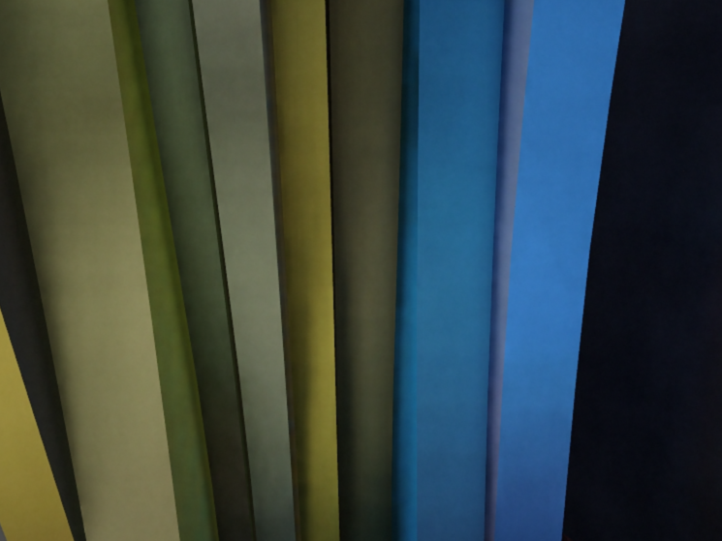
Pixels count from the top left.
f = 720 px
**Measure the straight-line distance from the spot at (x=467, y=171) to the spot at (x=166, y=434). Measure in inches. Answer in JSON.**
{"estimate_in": 1.2}

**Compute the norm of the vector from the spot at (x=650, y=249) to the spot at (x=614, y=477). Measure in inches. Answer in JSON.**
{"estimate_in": 1.4}

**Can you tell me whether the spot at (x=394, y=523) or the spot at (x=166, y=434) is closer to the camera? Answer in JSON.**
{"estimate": "spot at (x=166, y=434)"}

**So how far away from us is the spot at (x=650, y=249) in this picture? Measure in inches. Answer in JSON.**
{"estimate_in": 3.9}

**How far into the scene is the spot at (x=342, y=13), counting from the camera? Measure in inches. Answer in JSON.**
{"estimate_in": 2.3}

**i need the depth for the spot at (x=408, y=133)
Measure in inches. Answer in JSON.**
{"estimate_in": 2.4}

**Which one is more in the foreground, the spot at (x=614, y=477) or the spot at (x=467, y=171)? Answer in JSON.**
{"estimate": "spot at (x=467, y=171)"}

